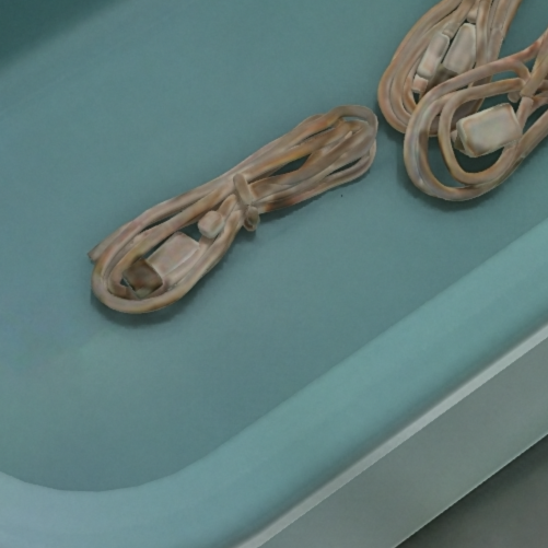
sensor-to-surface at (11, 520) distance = 9.3 inches
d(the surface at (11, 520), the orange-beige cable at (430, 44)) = 10.5 inches
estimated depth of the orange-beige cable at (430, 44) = 18.6 inches
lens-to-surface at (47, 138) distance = 18.4 inches
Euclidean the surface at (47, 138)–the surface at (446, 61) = 4.5 inches
